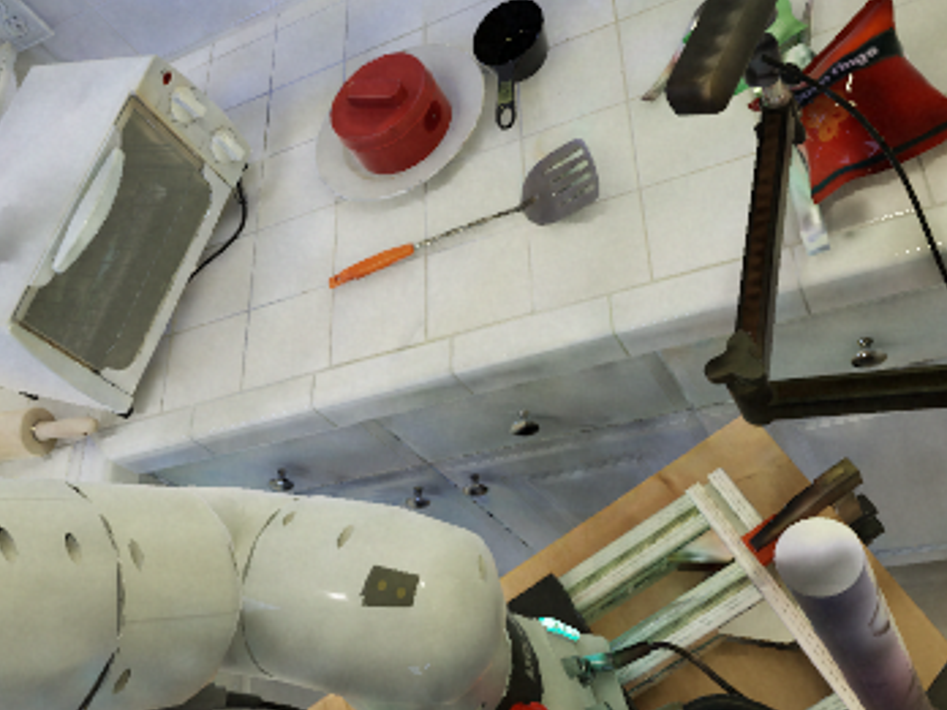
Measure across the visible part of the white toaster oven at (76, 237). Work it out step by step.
Actual size ≈ 40.9 cm
Endpoints: (6, 388), (160, 58)
Size in pixels = √((160 - 6)² + (388 - 58)²) = 364 px
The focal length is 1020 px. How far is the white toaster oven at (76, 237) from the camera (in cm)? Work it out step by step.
Distance = focal length · actual size / size in pixels = 1020 · 40.9 / 364 = 114.6 cm
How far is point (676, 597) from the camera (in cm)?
89.2
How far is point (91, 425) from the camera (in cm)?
114.3
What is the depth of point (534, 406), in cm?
105.0
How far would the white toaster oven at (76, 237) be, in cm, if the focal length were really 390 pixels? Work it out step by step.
Distance = focal length · actual size / size in pixels = 390 · 40.9 / 364 = 43.8 cm
